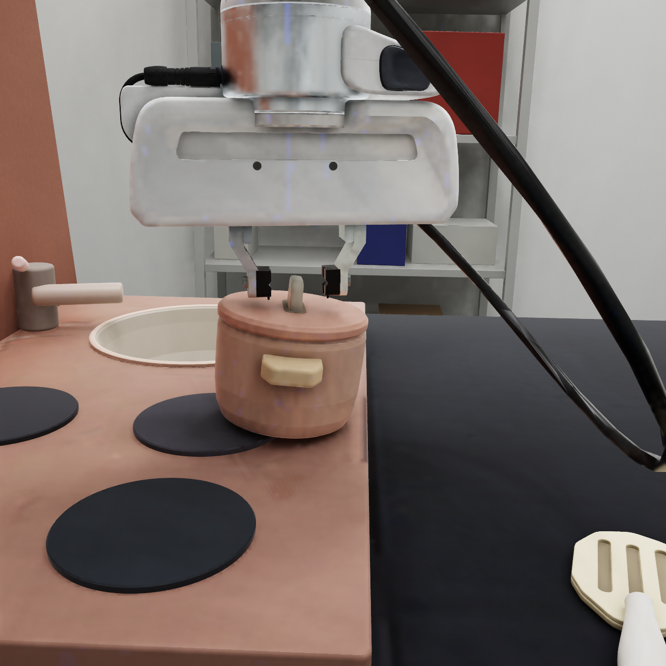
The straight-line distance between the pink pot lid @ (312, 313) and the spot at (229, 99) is 13.9 cm.
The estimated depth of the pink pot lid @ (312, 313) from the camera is 46.5 cm.
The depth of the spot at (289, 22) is 38.8 cm.
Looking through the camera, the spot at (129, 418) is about 49.6 cm away.
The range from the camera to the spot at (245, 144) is 42.7 cm.
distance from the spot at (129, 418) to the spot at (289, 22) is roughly 27.4 cm
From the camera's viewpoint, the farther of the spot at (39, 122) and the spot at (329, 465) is the spot at (39, 122).
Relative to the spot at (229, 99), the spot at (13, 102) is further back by 25.9 cm.
